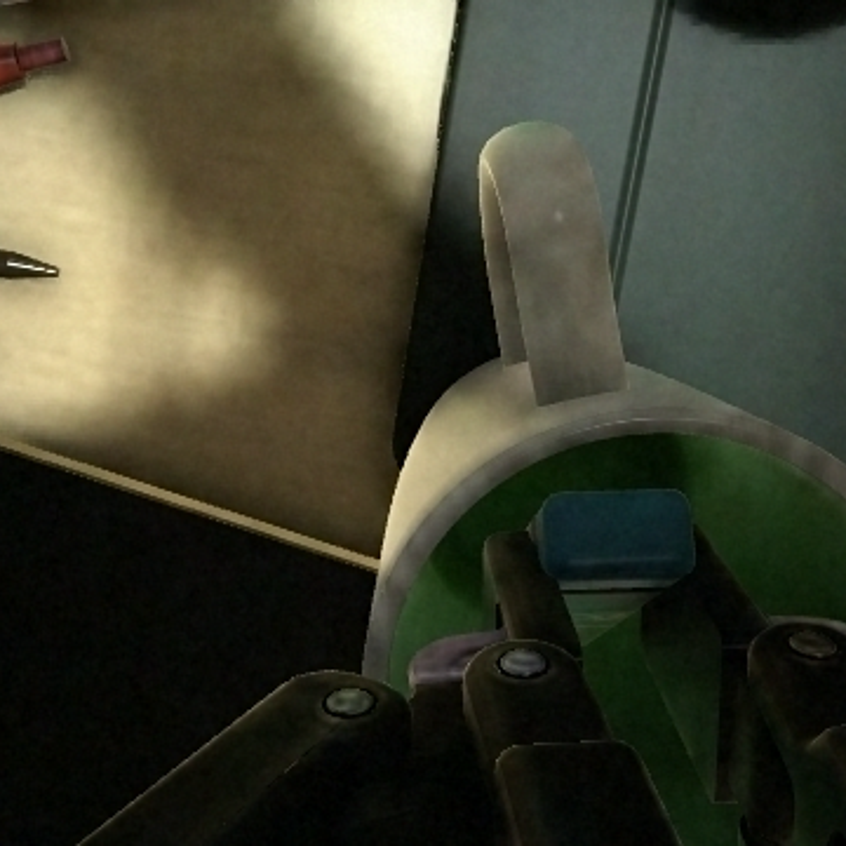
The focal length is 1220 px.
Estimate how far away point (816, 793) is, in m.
0.105
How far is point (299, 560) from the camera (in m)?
0.328
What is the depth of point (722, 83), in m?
0.307
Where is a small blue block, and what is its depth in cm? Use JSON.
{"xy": [576, 532], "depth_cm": 14.9}
